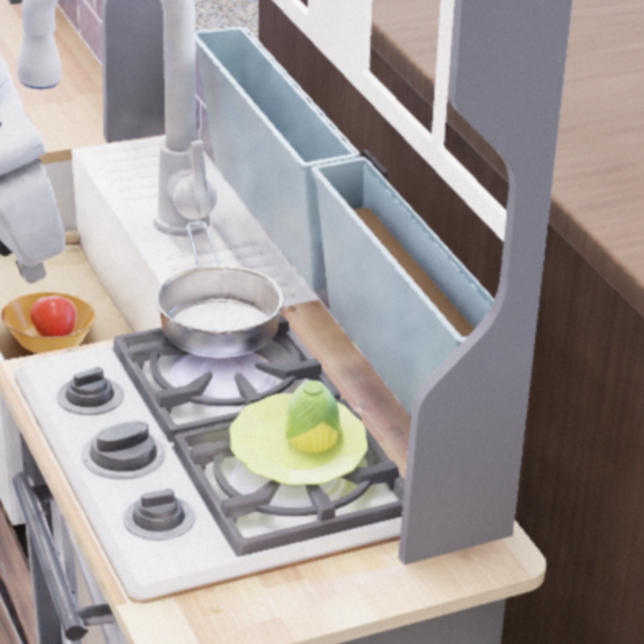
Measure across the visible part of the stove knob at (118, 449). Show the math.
Physical span ≈ 4.7 cm
Endpoints: (91, 459), (153, 438)
Apparent span = √((153 - 91)² + (459 - 438)²) = 65 px
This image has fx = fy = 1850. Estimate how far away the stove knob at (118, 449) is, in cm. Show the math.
Distance from the camera = focal length · physical span / apparent span = 1850 · 4.7 / 65 = 133.8 cm
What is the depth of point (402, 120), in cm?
130.6
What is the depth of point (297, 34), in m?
1.84
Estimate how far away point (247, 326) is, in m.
1.44
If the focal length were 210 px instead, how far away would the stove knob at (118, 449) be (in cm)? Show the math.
Distance from the camera = focal length · physical span / apparent span = 210 · 4.7 / 65 = 15.2 cm
